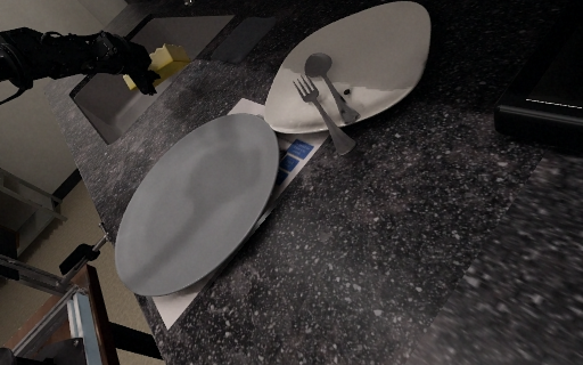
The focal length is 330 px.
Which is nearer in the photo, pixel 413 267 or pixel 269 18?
pixel 413 267

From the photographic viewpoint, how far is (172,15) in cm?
115.9

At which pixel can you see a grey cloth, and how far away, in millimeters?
(231,49), 665 millimeters

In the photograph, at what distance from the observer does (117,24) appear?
61.86 inches

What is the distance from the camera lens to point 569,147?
0.232 m

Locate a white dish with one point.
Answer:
(401, 40)

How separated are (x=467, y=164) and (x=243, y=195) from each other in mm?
233

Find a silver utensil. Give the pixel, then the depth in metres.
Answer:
(320, 62), 0.460 metres

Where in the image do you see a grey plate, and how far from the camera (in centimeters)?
(223, 201), 40.0 centimeters

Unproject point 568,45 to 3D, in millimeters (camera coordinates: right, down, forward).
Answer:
(207, -102, 247)

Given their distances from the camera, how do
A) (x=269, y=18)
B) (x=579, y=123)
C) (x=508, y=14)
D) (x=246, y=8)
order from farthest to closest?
(x=246, y=8) → (x=269, y=18) → (x=508, y=14) → (x=579, y=123)

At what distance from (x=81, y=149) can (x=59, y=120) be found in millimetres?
403

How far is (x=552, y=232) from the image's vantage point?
217 millimetres

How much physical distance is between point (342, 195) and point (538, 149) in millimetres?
160

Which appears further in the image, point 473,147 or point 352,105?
point 352,105

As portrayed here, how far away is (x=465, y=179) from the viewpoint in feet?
0.879

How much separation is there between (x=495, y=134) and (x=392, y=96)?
10.6 cm

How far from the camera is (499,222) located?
0.778ft

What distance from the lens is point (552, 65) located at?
24.4 cm

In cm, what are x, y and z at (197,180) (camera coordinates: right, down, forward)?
(-13.0, -0.2, 45.6)

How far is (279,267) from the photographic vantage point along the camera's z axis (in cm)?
31.3

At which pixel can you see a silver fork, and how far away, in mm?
[339, 139], 331 mm
